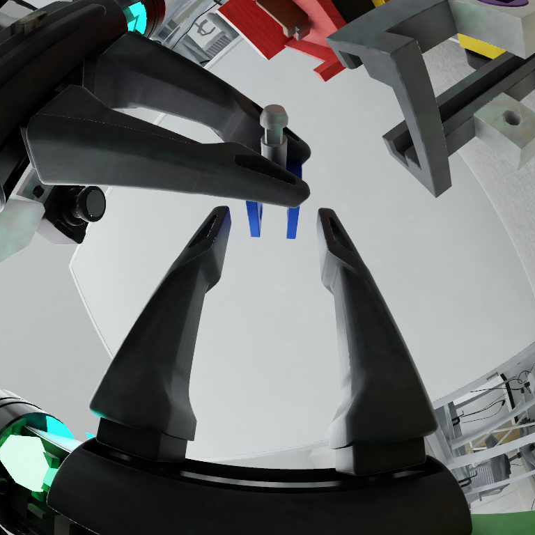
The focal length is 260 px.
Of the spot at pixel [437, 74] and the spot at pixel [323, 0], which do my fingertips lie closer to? The spot at pixel [323, 0]
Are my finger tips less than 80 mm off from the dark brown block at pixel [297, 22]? No
